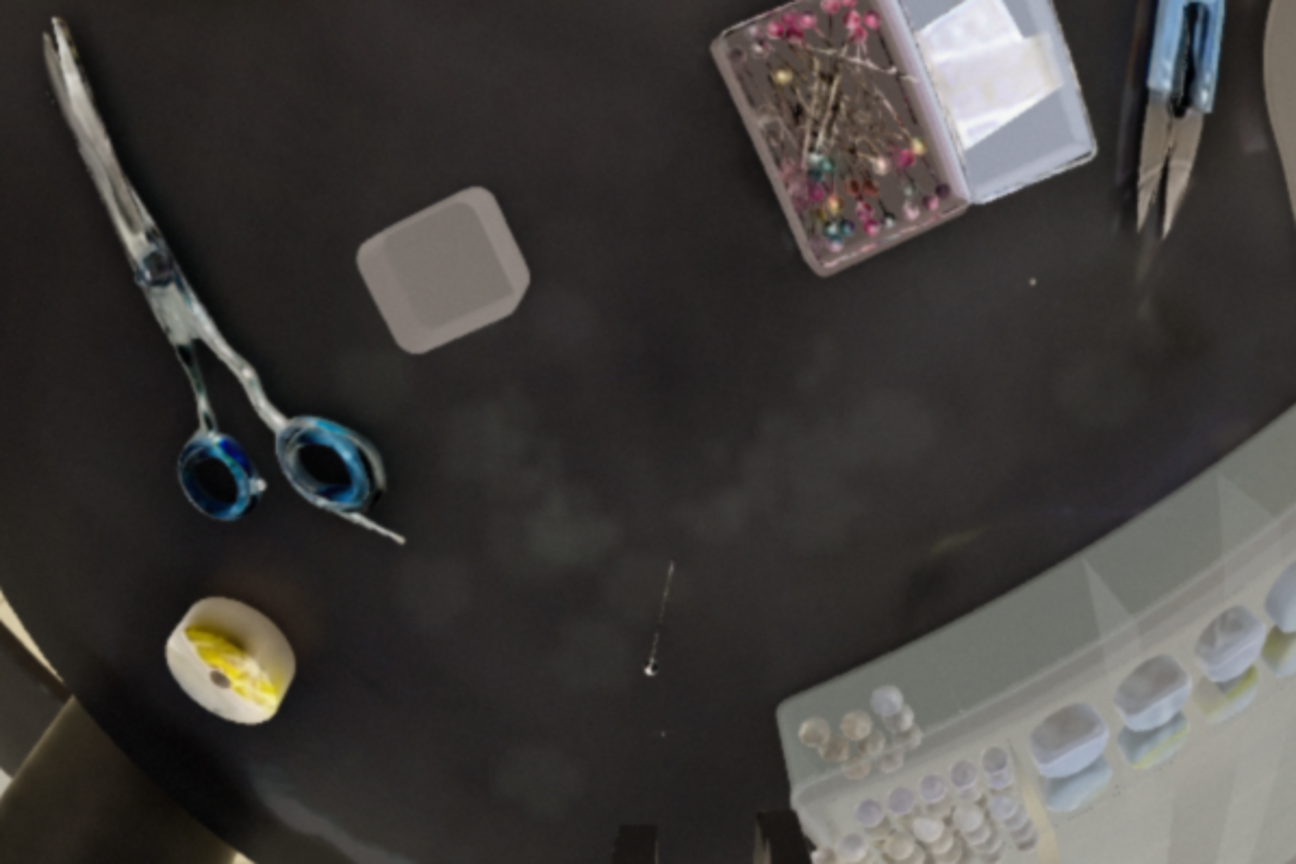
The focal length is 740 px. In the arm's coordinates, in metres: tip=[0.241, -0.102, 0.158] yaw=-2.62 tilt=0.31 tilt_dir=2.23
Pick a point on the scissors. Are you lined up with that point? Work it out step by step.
Scissors: at (157, 287)
Going straight down, the gripper lands at: (683, 594)
Error right in the image ~ -0.133 m
Error up in the image ~ 0.092 m
Image right, in the arm's axes = (cos(yaw), sin(yaw)) = (cos(-2.62), sin(-2.62)) = (-0.867, -0.498)
Image up, in the arm's axes = (-sin(yaw), cos(yaw)) = (0.498, -0.867)
Move = error right * image right + error up * image up = -0.133 * (-0.867, -0.498) + 0.092 * (0.498, -0.867) = (0.161, -0.014) m
Target = tip + move = (0.241, -0.102) + (0.161, -0.014) = (0.402, -0.116) m
Distance to move = sqrt(0.161**2 + (-0.014)**2) = 0.162 m
Lined up (within 0.02 m)? 0.162 >= 0.02, so no
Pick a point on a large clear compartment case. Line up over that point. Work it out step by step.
Large clear compartment case: at (1030, 628)
Going straight down, the gripper lands at: (683, 594)
Error right in the image ~ 0.099 m
Error up in the image ~ -0.008 m
Image right, in the arm's axes = (cos(yaw), sin(yaw)) = (cos(-2.62), sin(-2.62)) = (-0.867, -0.498)
Image up, in the arm's axes = (-sin(yaw), cos(yaw)) = (0.498, -0.867)
Move = error right * image right + error up * image up = 0.099 * (-0.867, -0.498) + (-0.008) * (0.498, -0.867) = (-0.090, -0.042) m
Target = tip + move = (0.241, -0.102) + (-0.090, -0.042) = (0.151, -0.144) m
Distance to move = sqrt((-0.090)**2 + (-0.042)**2) = 0.099 m
Already lined up (within 0.02 m)? 0.099 >= 0.02, so no
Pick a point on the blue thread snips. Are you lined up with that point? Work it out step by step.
Blue thread snips: at (1199, 96)
Going straight down, the gripper lands at: (683, 594)
Error right in the image ~ 0.129 m
Error up in the image ~ 0.140 m
Image right, in the arm's axes = (cos(yaw), sin(yaw)) = (cos(-2.62), sin(-2.62)) = (-0.867, -0.498)
Image up, in the arm's axes = (-sin(yaw), cos(yaw)) = (0.498, -0.867)
Move = error right * image right + error up * image up = 0.129 * (-0.867, -0.498) + 0.140 * (0.498, -0.867) = (-0.042, -0.186) m
Target = tip + move = (0.241, -0.102) + (-0.042, -0.186) = (0.199, -0.288) m
Distance to move = sqrt((-0.042)**2 + (-0.186)**2) = 0.191 m
Lined up (within 0.02 m)? 0.191 >= 0.02, so no
